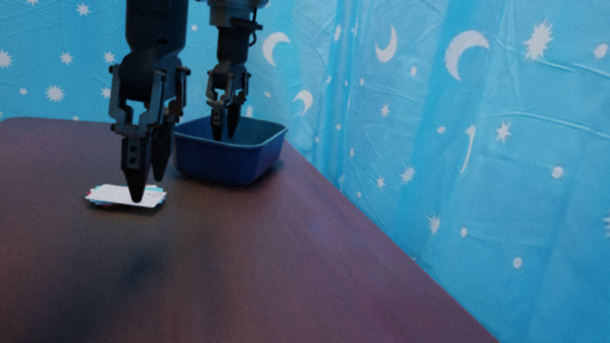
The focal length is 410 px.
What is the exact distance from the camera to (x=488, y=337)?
1.253 feet

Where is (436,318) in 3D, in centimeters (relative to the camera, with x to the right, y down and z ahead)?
(12.8, 14.3, 39.8)

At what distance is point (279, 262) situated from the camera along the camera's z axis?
0.456m

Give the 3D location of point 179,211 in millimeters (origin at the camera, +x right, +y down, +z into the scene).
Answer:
(-165, 53, 542)

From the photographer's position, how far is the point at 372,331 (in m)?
0.366

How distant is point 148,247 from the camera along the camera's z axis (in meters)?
0.445

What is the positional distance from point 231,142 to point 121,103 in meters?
0.521

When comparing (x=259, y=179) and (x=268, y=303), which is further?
(x=259, y=179)

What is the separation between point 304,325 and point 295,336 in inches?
0.70

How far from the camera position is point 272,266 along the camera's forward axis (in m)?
0.446

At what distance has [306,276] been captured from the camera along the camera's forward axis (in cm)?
43.6

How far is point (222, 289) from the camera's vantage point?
15.44 inches

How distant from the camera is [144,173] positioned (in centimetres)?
34.7

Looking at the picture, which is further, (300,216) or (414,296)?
(300,216)

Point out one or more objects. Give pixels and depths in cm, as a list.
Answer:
- white card [124,192]: 54.3 cm

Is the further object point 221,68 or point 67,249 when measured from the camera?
point 221,68

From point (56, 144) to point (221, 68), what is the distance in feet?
1.136

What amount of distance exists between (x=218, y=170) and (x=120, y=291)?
293mm
